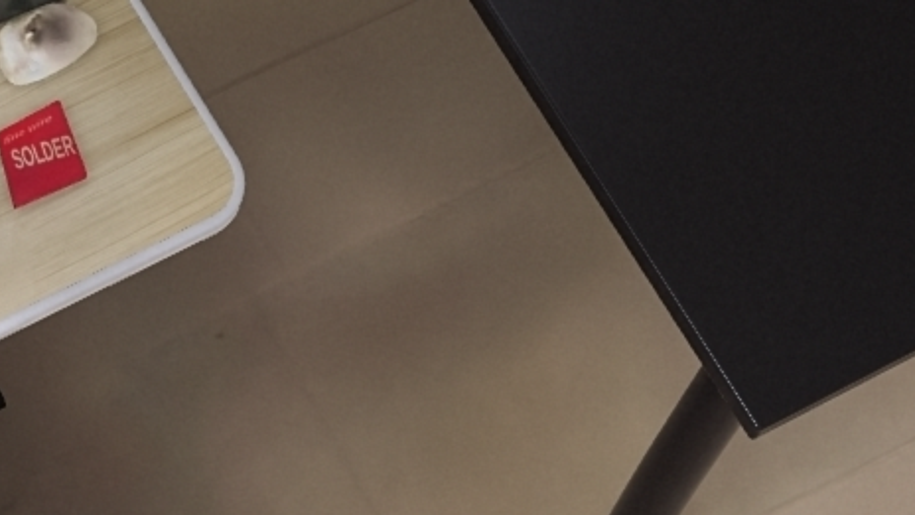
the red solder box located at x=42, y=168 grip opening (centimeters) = 6
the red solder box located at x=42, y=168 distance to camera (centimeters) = 320
